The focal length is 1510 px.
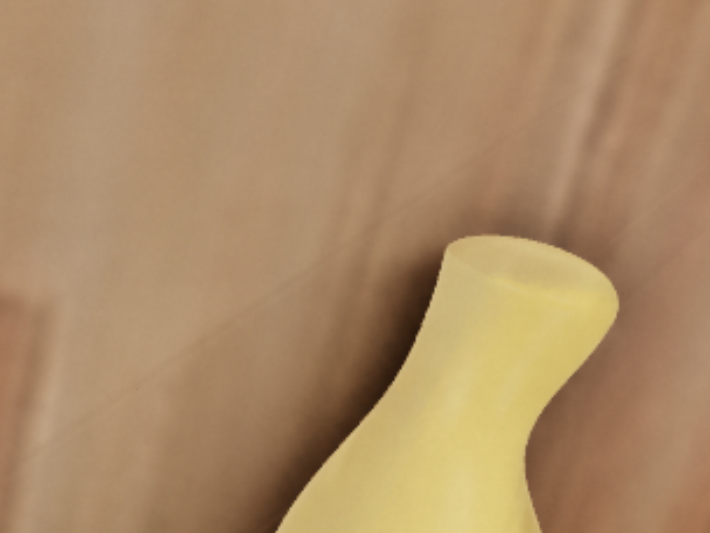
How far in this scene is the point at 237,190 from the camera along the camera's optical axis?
0.096 meters

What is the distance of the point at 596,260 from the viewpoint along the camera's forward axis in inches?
3.86

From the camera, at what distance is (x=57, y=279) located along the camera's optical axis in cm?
9.8

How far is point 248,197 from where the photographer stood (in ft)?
0.315

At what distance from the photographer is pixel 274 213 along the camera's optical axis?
9.6 centimetres

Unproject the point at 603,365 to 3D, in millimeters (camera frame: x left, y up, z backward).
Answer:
(-16, -7, -101)

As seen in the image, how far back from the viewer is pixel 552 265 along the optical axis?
0.291 ft

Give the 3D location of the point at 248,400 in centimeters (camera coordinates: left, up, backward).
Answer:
(0.7, -0.9, -10.1)

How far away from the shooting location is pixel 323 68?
0.305ft

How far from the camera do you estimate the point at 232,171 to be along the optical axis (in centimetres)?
9.5

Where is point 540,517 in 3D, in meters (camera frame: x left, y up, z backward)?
(-0.013, -0.017, -0.105)

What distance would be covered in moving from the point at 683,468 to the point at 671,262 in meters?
0.015

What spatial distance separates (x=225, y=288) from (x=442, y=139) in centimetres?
1.7

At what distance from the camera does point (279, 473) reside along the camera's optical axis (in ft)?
0.339

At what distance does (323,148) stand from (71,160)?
0.052 ft
